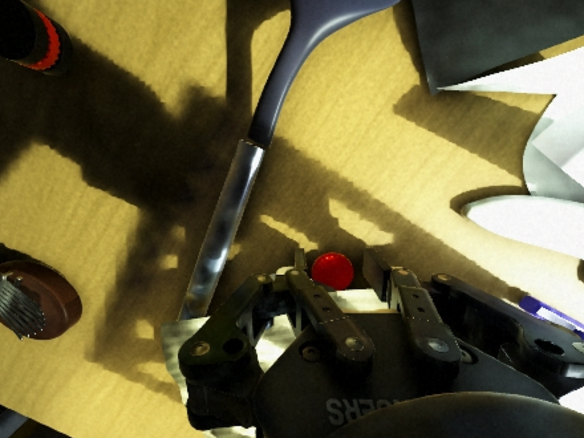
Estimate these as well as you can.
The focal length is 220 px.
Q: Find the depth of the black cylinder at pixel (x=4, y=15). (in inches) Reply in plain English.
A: The camera sees the black cylinder at pixel (x=4, y=15) at a depth of 4.4 inches.
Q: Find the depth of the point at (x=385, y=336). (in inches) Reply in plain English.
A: The camera sees the point at (x=385, y=336) at a depth of 3.2 inches.
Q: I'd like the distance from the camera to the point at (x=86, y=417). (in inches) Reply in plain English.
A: The point at (x=86, y=417) appears at a camera distance of 8.5 inches.
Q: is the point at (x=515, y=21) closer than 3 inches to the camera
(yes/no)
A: no
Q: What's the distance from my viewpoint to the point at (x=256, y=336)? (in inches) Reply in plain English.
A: Along the camera's viewing axis, the point at (x=256, y=336) is 4.1 inches out.
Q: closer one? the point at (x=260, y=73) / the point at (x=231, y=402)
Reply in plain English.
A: Of the point at (x=260, y=73) and the point at (x=231, y=402), the camera is closer to the point at (x=231, y=402).
